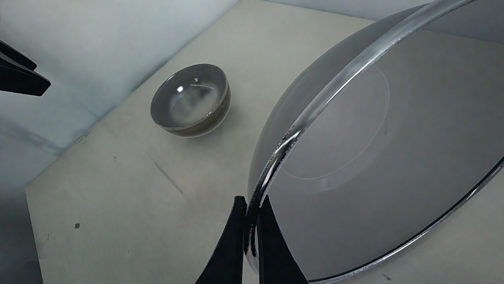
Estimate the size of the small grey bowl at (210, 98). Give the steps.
Real size ≈ 13.4 cm
Opposite edges: (153, 121), (229, 83)
Size in pixels = √((229 - 153)² + (121 - 83)²) = 85 px
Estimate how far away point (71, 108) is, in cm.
44.5
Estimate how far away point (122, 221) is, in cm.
33.5
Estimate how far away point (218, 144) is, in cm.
35.9
